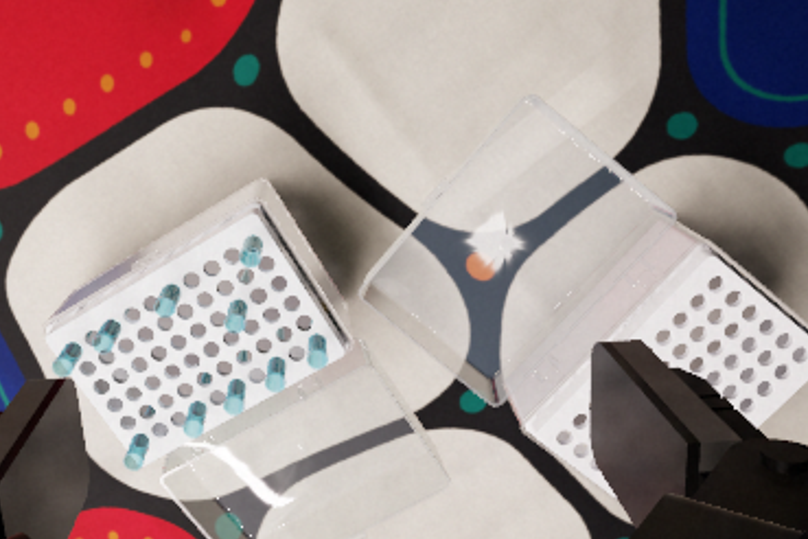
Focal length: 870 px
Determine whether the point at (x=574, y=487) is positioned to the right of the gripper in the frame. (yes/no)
Yes

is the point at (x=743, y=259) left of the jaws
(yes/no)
No

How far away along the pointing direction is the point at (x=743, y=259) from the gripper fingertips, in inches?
Approx. 11.0 inches.

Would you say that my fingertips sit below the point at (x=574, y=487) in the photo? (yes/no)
No.

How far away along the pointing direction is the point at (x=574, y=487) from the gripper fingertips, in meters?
About 0.284 meters, forward only.

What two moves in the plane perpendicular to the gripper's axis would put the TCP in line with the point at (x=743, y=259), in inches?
The gripper should go 8.4 inches to the right and 2.2 inches down.

